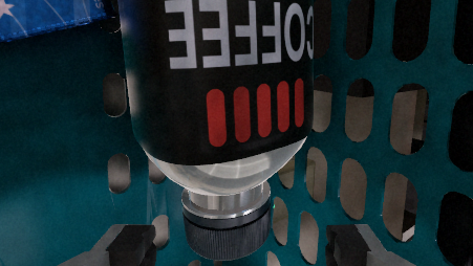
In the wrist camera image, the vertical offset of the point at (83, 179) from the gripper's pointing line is 0.016 m up.
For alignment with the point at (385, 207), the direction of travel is right.
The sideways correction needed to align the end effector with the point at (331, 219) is 0.040 m right.
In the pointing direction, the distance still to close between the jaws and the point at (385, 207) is 0.185 m.
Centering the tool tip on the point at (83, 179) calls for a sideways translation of 0.070 m left.
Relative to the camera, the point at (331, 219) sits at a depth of 0.126 m.
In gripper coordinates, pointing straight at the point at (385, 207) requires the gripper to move down.
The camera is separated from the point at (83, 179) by 0.123 m.
